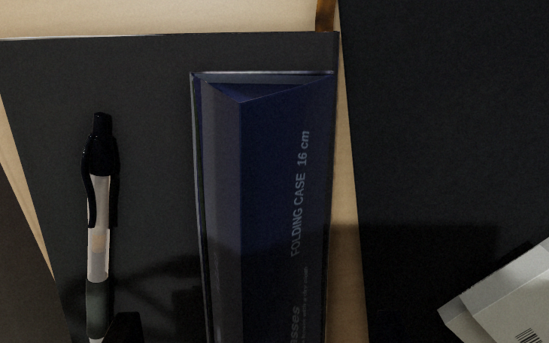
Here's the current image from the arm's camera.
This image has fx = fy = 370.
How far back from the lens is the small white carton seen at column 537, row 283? It's roughly 18.3 cm from the lens.
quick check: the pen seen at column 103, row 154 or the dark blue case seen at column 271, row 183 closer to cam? Going with the dark blue case.
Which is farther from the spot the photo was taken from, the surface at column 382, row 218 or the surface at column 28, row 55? The surface at column 382, row 218 is further away.
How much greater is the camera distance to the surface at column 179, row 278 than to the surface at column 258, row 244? The surface at column 179, row 278 is farther by 6.8 cm.
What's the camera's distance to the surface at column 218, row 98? About 12.3 cm.
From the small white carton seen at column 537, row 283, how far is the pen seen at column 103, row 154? It's about 21.3 cm.
